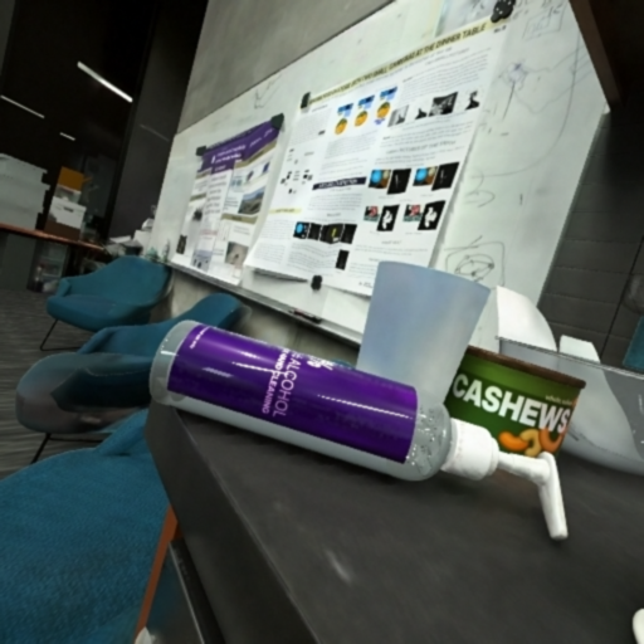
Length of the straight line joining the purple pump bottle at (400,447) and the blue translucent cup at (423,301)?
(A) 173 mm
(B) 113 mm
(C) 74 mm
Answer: B
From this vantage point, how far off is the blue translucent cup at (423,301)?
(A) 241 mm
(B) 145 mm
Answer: A
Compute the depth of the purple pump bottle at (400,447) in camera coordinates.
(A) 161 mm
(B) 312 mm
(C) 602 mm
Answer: A
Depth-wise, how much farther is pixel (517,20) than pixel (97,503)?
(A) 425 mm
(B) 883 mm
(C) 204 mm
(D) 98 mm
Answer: C
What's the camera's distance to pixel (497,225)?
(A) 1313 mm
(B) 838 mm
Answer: B
